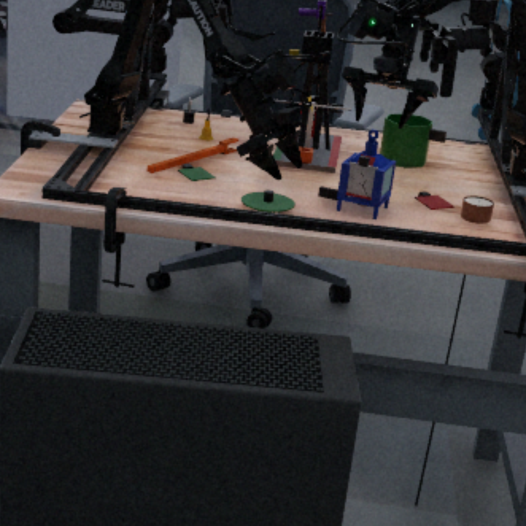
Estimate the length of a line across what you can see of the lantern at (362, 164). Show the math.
Actual size: about 10.1 cm
Edges: (343, 161), (393, 171)
Apparent size = sqrt((393 - 343)^2 + (171 - 161)^2) = 51 px
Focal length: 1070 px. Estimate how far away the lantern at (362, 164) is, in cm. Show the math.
Depth = focal length * actual size / apparent size = 1070 * 10.1 / 51 = 211.9 cm
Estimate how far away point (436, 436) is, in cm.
294.6
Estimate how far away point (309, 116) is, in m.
2.339
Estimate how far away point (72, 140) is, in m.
2.299
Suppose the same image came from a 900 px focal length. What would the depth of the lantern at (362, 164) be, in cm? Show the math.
Depth = focal length * actual size / apparent size = 900 * 10.1 / 51 = 178.2 cm
